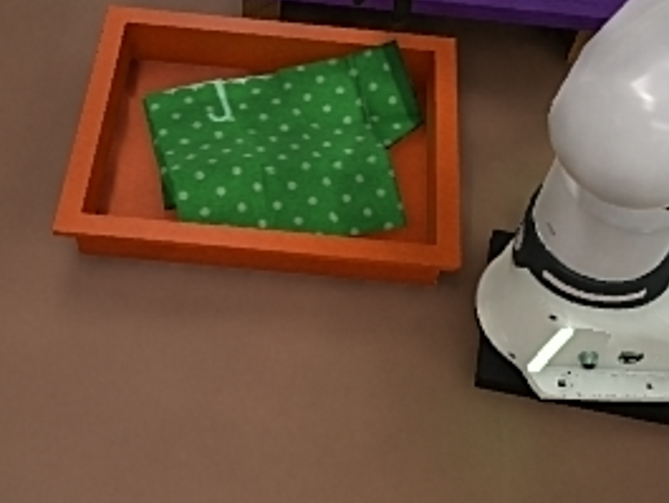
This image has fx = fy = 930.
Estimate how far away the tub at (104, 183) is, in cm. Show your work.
True span ~ 37.4 cm
Opposite edges: (78, 128), (459, 162)
Span in pixels = sqrt((459 - 78)**2 + (162 - 128)**2) = 383 px
Depth = focal length * true span / span in pixels = 930 * 37.4 / 383 = 90.8 cm
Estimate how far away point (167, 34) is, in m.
1.000
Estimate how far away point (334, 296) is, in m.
0.899
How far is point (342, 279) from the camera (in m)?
0.910
